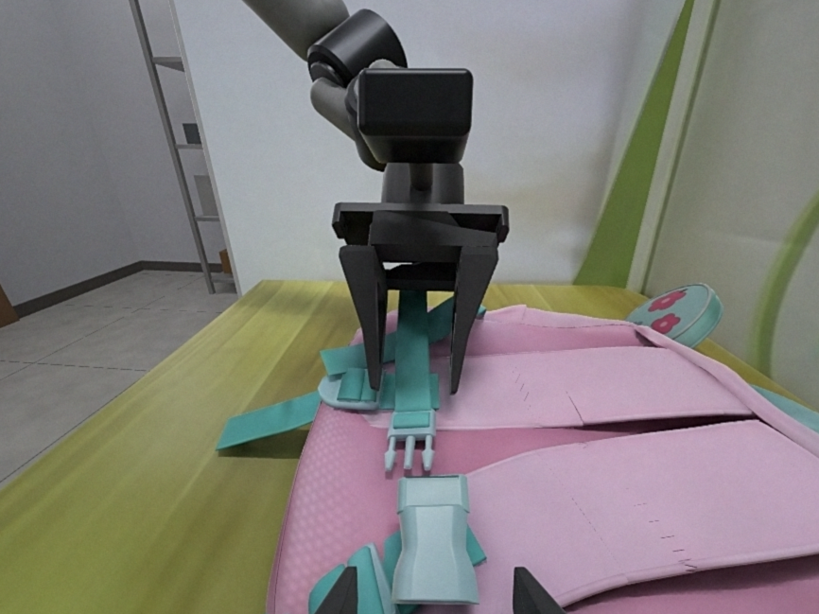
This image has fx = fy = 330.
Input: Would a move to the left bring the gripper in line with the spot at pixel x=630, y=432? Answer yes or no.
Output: no
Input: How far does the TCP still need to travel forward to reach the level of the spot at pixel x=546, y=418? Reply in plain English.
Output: I'd say 3.7in.
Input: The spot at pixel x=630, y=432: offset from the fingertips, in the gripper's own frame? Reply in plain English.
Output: You'd move 4.7in to the right, 0.4in down and 3.9in forward.
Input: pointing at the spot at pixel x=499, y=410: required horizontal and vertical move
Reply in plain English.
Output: Just 1.7in to the right and 0.1in up.
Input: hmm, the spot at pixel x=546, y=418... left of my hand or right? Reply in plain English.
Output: It's right for the spot at pixel x=546, y=418.
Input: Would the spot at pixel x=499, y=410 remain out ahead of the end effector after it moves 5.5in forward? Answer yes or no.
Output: no
